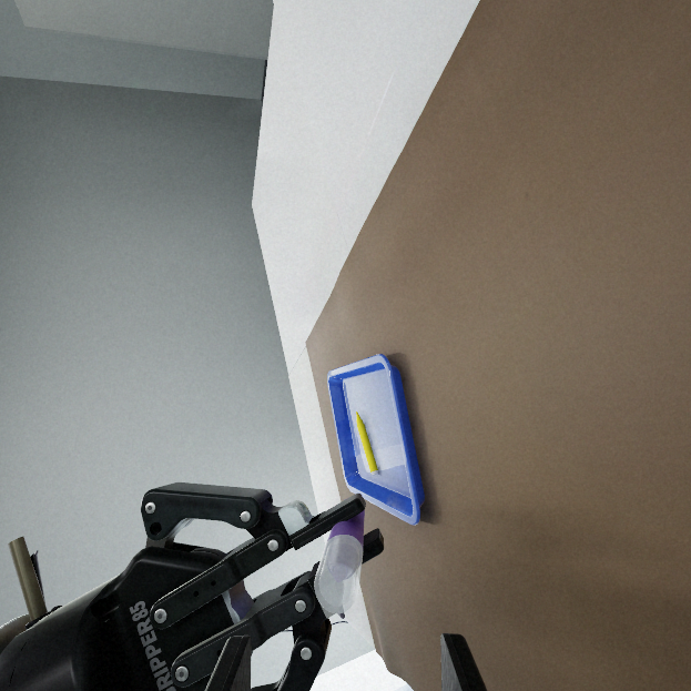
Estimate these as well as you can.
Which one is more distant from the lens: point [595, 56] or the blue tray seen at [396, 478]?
the blue tray seen at [396, 478]

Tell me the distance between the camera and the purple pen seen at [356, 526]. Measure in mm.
178 mm

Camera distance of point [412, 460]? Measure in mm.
593 mm

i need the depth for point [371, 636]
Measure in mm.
943 mm

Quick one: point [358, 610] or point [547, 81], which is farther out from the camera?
point [358, 610]

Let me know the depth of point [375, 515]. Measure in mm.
803 mm

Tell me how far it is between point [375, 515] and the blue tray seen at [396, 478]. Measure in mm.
173 mm

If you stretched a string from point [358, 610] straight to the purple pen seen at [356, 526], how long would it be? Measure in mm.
1029 mm

